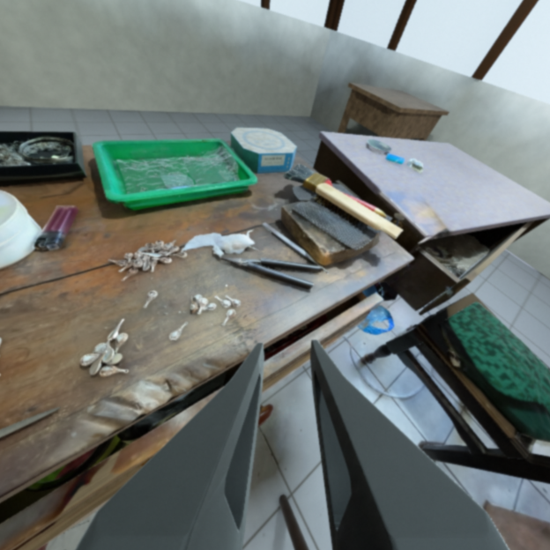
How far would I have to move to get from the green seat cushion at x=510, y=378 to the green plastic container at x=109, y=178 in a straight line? About 1.135m.
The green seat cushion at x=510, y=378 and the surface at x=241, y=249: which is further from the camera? My answer is the green seat cushion at x=510, y=378.
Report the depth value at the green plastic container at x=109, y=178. Its depth is about 0.316m.
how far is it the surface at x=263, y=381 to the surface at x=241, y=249 Close to 0.184m.
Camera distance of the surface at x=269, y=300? 0.264m, roughly.
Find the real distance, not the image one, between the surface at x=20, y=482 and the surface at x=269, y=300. approx 0.235m
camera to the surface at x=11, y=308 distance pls Roughly 0.220m.
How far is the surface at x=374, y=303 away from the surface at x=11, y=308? I'd say 0.461m.
